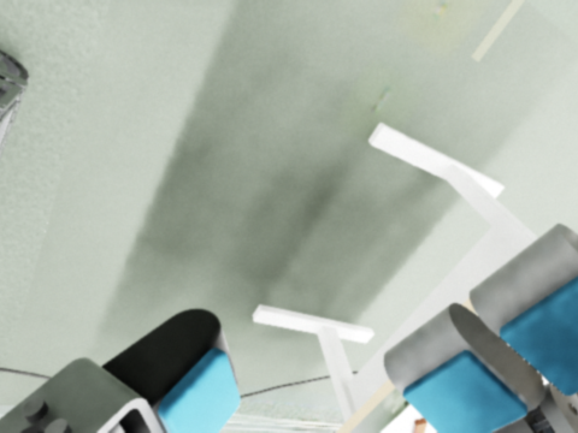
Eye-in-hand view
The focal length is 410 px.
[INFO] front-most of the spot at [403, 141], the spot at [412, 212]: spot at [403, 141]
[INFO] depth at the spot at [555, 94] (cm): 106.7
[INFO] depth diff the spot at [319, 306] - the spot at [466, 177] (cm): 33.9
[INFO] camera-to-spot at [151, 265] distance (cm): 113.2
